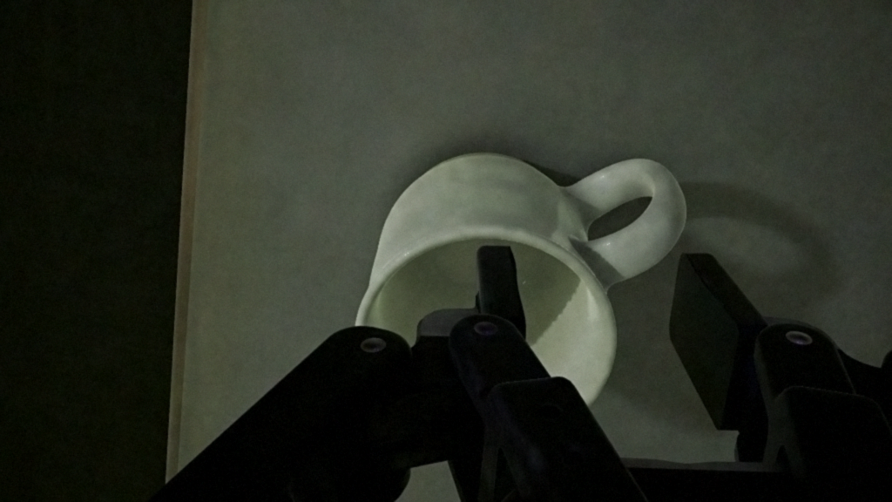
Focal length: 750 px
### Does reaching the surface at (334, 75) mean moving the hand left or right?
Left.

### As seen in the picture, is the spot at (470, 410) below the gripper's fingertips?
Yes.

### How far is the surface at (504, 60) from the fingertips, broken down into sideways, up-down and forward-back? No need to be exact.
1 cm left / 3 cm up / 16 cm forward.

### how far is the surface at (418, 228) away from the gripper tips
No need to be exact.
About 9 cm.

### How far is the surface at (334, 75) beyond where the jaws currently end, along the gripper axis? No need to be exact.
About 16 cm.

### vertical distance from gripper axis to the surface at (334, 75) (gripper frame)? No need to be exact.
2 cm up.

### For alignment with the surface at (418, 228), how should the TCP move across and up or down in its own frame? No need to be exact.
4 cm left / 2 cm down.

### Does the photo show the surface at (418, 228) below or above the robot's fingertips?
Above.

